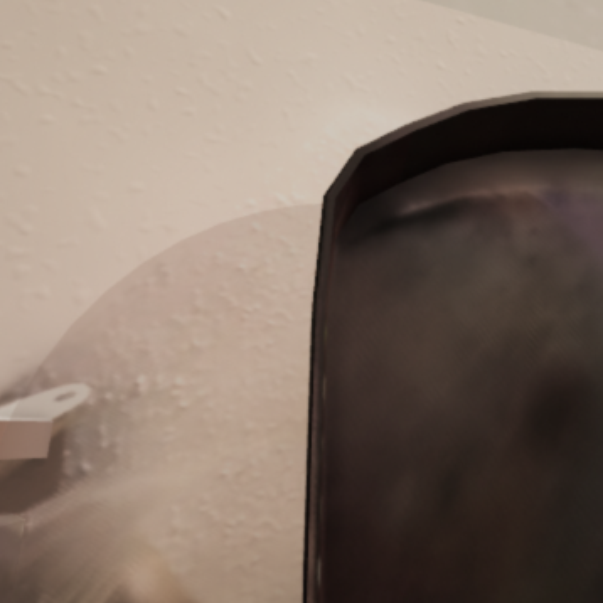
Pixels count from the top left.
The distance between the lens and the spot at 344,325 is 163 millimetres.
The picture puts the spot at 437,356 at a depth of 159 millimetres.
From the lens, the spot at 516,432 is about 151 millimetres away.
